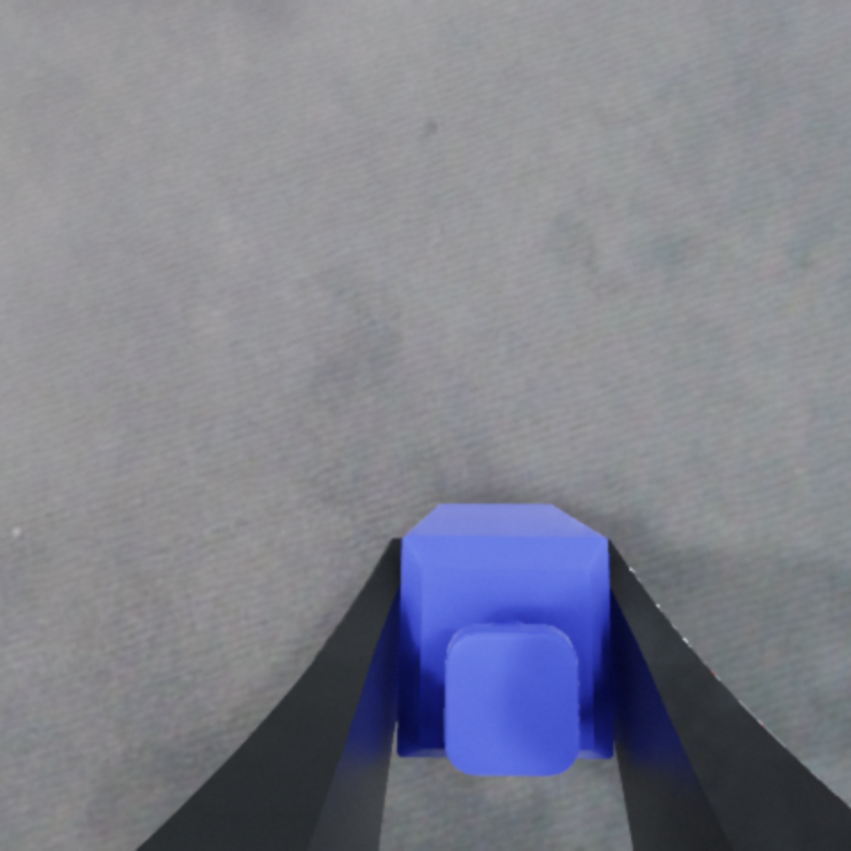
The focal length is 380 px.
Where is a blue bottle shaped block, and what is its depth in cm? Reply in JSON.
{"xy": [502, 644], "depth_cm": 6.3}
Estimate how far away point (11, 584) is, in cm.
17.2
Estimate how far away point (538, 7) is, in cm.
18.6
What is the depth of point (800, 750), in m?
0.152
